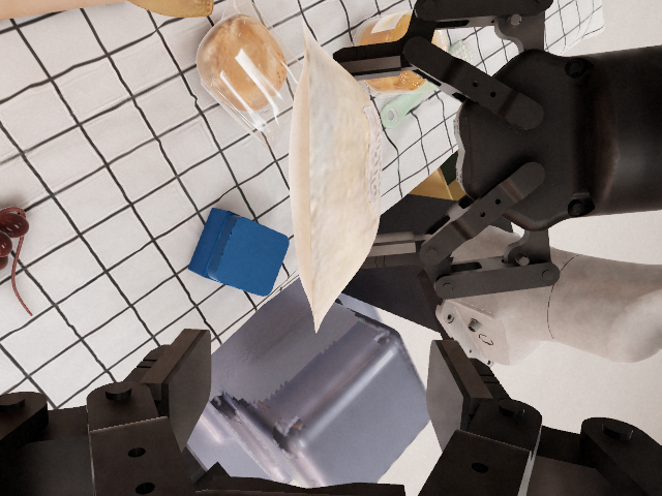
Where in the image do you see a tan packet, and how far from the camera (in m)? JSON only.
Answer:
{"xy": [336, 251], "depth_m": 0.190}

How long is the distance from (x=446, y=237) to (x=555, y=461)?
0.524 ft

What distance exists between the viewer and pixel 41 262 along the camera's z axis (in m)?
0.416

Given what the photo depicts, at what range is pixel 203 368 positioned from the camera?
0.467 feet

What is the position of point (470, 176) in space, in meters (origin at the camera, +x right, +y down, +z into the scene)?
(0.066, -0.034, 0.245)

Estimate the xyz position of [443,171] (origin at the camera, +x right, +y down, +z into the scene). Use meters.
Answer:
(0.295, -0.202, 1.363)

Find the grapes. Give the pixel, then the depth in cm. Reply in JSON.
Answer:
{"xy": [11, 222], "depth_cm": 37.7}

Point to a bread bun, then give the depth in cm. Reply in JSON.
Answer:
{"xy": [228, 52], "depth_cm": 42.8}

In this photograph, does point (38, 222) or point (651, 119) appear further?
point (38, 222)

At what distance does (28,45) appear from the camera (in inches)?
15.12

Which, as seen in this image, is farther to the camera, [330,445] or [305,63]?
[330,445]

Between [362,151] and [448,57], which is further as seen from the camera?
[448,57]

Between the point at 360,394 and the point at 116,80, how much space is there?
0.432m

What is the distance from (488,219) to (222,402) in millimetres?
575

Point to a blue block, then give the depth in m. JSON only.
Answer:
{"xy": [227, 243], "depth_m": 0.448}

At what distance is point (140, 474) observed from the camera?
0.073 m

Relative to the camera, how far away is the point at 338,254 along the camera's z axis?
0.631 ft

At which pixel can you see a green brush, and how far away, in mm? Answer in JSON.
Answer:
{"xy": [399, 107], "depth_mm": 604}

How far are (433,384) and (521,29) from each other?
17.4 centimetres

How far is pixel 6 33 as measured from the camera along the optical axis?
37.5 centimetres

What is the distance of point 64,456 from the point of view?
9.9cm

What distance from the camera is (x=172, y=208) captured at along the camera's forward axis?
47.1cm
